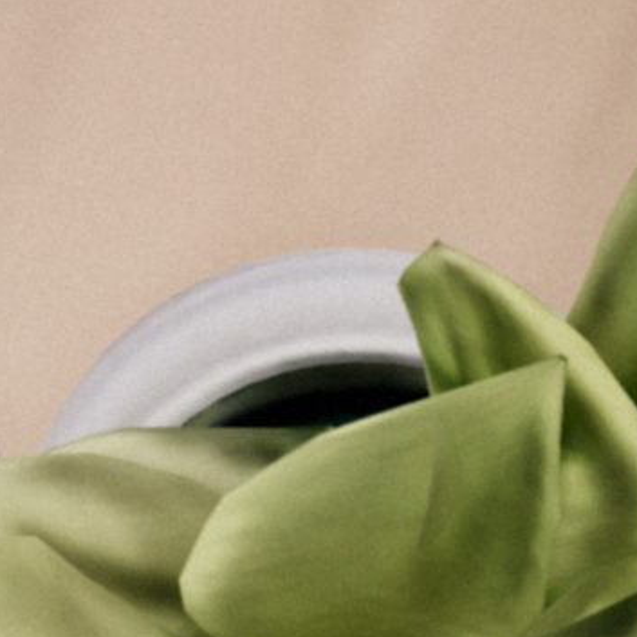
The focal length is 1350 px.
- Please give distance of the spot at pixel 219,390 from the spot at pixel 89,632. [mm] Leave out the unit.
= 33
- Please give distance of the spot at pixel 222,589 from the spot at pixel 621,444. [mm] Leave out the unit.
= 28
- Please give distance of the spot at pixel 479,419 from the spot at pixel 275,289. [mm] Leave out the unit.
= 44
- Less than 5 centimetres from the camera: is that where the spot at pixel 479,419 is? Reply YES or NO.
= NO
